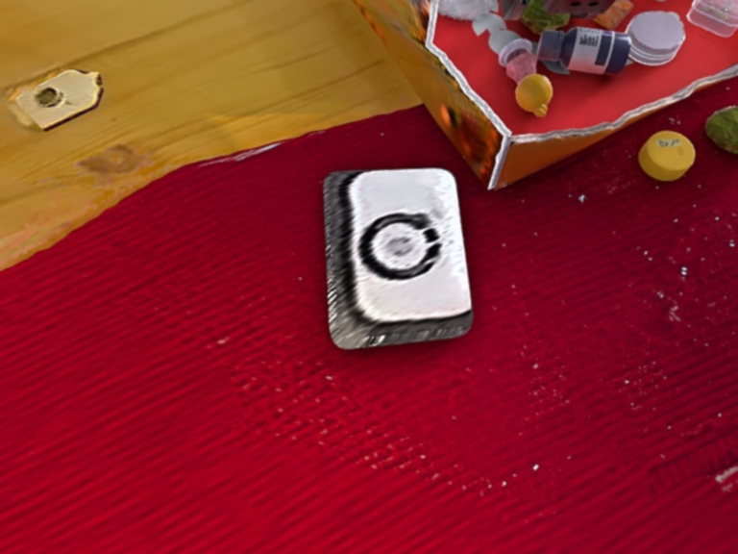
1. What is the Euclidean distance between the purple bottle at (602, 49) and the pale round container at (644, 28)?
47 millimeters
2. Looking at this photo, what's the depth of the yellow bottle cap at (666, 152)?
365 millimeters
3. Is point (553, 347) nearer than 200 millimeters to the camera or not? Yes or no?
no
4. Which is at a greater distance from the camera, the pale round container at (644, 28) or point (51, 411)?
the pale round container at (644, 28)
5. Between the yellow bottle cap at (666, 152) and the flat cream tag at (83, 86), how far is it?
403 millimeters
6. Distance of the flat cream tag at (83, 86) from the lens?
410 millimeters
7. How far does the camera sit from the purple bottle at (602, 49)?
375 millimeters
